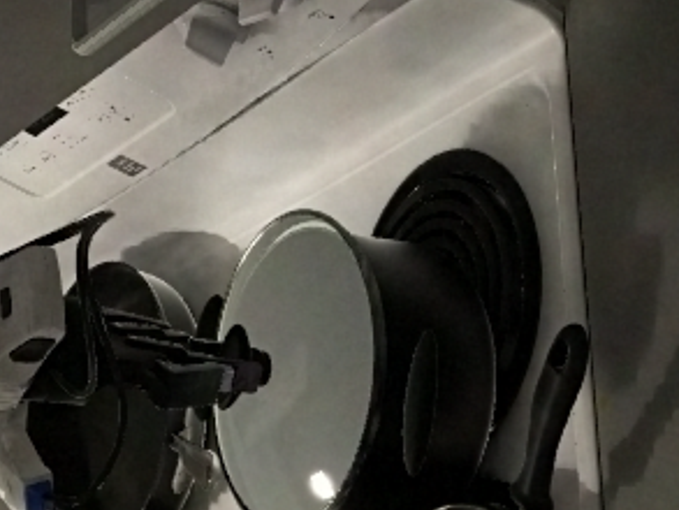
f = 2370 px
From the camera, how far is the cookware at (314, 348)? (Unit: feet) Roughly is fine.
5
How far away does the black pot at (446, 406) sit from the point where this was shot? (Unit: feet) Roughly is fine.
5
From where this photo was taken, how far away is the point at (409, 226)? (Unit: feet) Roughly is fine.
6
Tell me the distance from the camera to the point at (93, 439). (Unit: feet) Roughly is fine.
7
So how far away from us is the point at (510, 344) in this picture? (Unit: feet) Roughly is fine.
6
What depth does the camera see the point at (612, 221) at? (Unit: feet) Roughly is fine.
5
